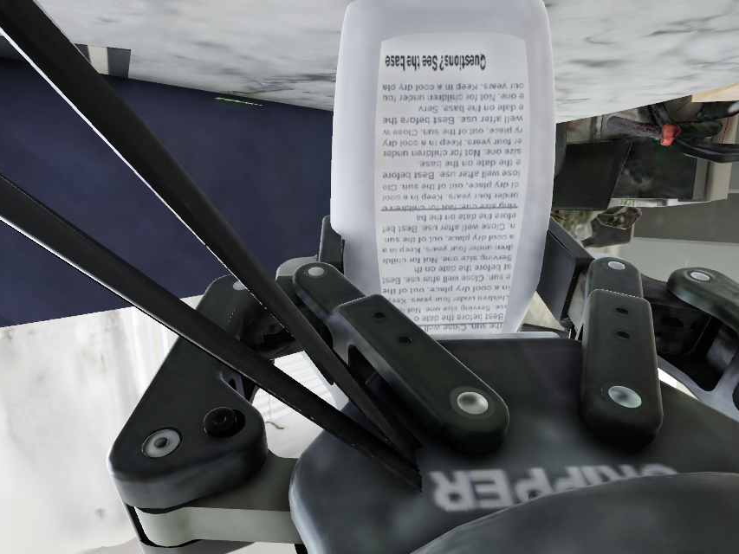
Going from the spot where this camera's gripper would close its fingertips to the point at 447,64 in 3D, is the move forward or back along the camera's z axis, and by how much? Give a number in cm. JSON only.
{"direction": "back", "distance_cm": 4.0}

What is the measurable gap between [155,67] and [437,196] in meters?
0.177

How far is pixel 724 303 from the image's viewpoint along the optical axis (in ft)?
0.358

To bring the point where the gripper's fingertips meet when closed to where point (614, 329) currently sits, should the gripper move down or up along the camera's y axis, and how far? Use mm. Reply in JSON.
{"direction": "down", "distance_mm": 27}

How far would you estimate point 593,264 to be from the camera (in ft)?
0.408

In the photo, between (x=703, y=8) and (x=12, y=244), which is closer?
(x=703, y=8)

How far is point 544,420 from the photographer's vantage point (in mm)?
80

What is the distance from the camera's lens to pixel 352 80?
0.133 m

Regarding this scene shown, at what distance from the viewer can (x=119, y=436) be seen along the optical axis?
2.84 inches

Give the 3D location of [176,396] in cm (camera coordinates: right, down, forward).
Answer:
(-3.4, 2.1, 8.0)

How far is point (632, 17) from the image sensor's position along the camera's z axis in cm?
17.5

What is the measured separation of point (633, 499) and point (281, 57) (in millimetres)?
224

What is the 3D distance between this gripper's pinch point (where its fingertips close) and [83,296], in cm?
17.7

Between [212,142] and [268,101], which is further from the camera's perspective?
[268,101]

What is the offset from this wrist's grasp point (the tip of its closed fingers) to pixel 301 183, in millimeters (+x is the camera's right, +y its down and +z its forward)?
(-72, -52, 165)

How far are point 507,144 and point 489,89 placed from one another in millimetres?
16

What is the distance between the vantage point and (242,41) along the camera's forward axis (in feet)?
0.629

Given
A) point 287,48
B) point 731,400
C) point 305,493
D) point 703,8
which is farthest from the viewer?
point 287,48

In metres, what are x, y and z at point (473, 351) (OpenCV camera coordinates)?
(0.021, 0.016, 0.095)

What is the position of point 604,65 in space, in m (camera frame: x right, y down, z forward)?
(0.123, -0.111, 0.244)

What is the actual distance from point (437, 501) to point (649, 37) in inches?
8.63

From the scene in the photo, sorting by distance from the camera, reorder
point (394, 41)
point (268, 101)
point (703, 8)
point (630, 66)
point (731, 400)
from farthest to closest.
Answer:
point (268, 101)
point (630, 66)
point (703, 8)
point (394, 41)
point (731, 400)

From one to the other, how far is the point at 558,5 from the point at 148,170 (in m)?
0.173

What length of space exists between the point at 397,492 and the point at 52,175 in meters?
0.231

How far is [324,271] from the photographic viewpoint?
0.118 m

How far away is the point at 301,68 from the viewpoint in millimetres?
236

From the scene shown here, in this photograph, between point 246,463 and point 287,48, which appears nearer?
point 246,463
